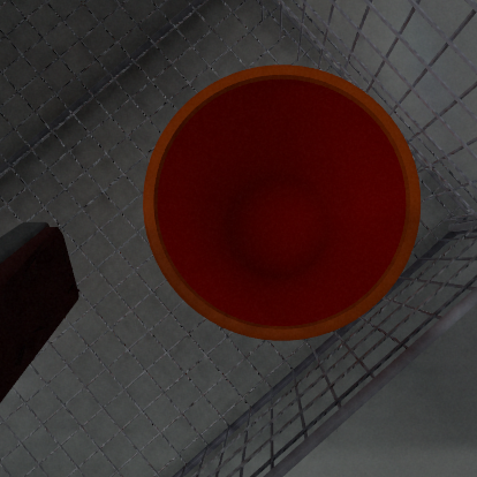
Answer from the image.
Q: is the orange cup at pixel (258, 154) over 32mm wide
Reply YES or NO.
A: YES
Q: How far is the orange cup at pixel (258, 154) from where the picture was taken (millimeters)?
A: 151mm
